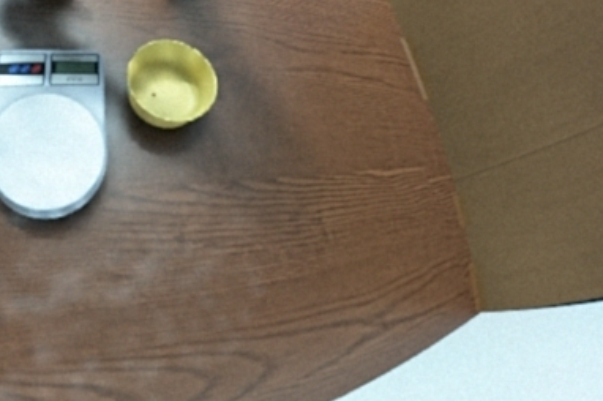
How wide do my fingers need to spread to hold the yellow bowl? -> Approx. 119 millimeters
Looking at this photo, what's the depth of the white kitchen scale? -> Approx. 369 millimeters
